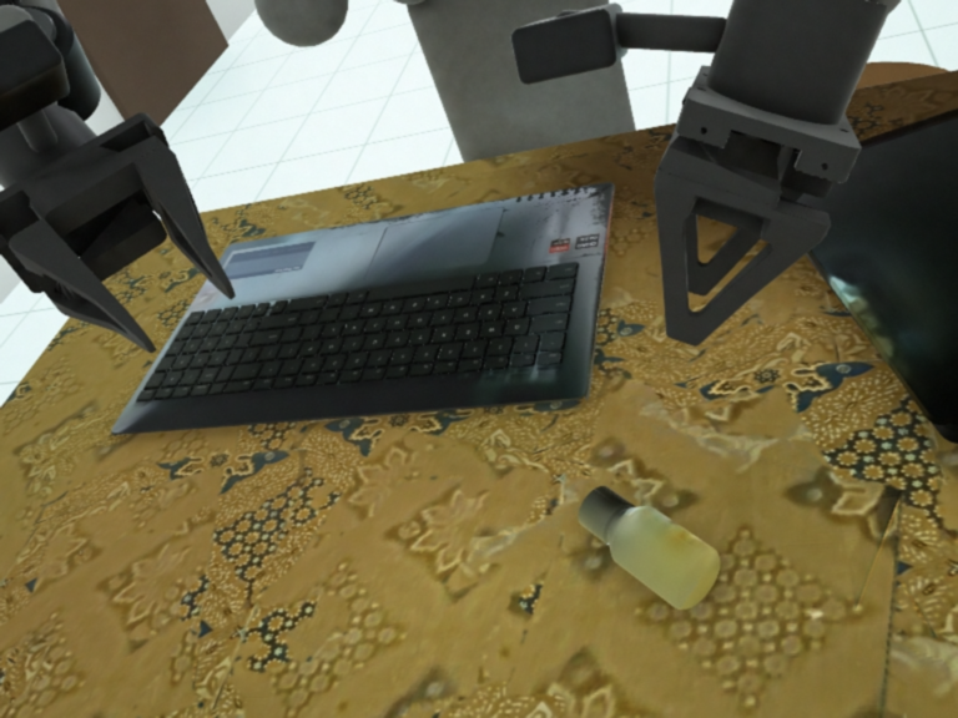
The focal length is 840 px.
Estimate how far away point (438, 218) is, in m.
0.702
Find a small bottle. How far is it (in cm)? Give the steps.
Location: (679, 580)
Opposite edges: (610, 520), (710, 589)
Span in the image = √((710 − 610)² + (589 − 520)²) = 121 px
Actual span ≈ 5.5 cm
Depth = focal length × actual span / span in the image = 840 × 5.5 / 121 = 38.2 cm
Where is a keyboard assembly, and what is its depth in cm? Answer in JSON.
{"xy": [311, 301], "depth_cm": 66.8}
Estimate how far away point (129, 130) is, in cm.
44.0
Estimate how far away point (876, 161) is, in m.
0.557
